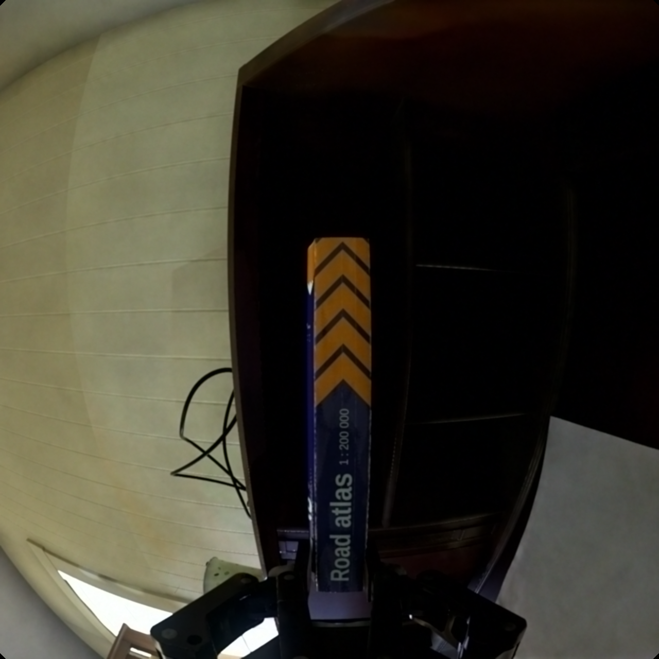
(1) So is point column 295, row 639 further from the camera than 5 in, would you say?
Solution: no
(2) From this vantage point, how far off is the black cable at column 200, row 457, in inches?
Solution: 10.0 in
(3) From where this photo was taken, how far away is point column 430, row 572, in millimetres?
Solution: 111 mm
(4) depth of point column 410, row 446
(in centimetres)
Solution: 39.0 cm
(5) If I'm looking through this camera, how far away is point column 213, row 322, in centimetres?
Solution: 49.9 cm
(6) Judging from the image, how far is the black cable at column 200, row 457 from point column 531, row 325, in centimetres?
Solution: 32.0 cm
